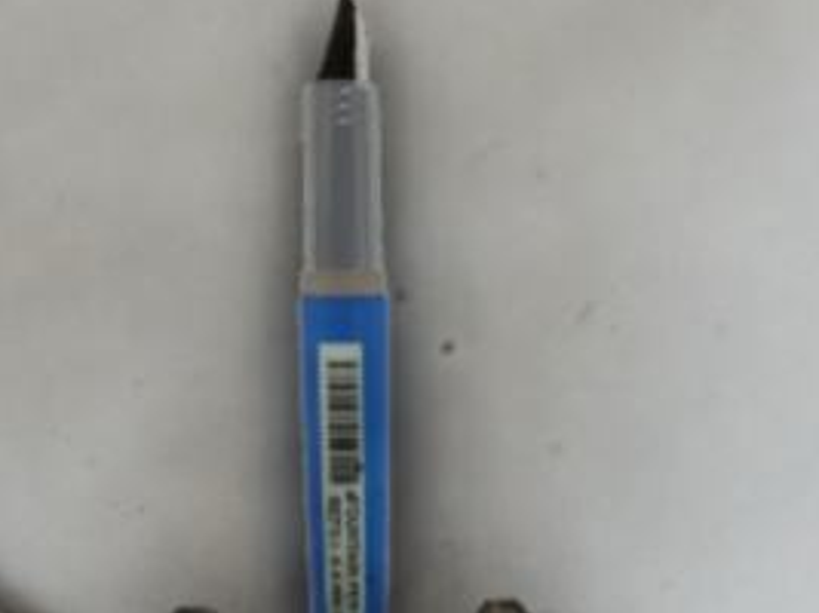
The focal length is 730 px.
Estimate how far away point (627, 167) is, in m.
0.102
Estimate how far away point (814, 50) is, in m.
0.098
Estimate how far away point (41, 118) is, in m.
0.101
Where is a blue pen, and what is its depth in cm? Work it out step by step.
Position in the image: (351, 406)
Edges: (301, 376), (389, 376)
Apparent span = 389 - 301 = 88 px
Actual span ≈ 1.2 cm
Depth = focal length × actual span / apparent span = 730 × 1.2 / 88 = 10.0 cm
